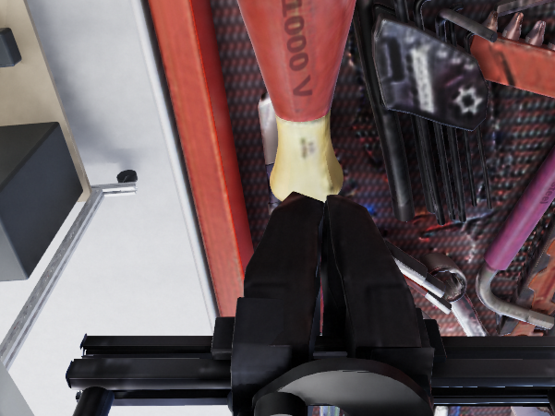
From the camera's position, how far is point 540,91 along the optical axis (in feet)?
0.621

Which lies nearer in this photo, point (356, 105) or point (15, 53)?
point (356, 105)

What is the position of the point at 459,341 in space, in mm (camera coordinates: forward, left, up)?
(107, -36, -26)

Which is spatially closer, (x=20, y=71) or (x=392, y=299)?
(x=392, y=299)

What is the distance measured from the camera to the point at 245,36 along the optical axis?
196mm

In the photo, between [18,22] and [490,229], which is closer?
[490,229]

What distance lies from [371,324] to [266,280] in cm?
2.3

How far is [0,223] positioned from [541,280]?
78.7 centimetres

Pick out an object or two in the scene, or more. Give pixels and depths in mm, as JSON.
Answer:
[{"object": "open tool drawer", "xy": [164, 40], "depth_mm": 169}]

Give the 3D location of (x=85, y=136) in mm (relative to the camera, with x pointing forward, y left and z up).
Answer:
(1131, 399, 152)

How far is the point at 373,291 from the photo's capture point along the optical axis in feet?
0.347

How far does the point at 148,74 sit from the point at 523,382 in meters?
0.138

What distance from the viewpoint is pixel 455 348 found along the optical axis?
0.107m

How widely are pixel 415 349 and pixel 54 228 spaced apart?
38.58 inches

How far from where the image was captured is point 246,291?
107 mm

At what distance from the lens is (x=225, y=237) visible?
0.696ft

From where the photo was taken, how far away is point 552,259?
24.4 centimetres

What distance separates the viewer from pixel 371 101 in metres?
0.201
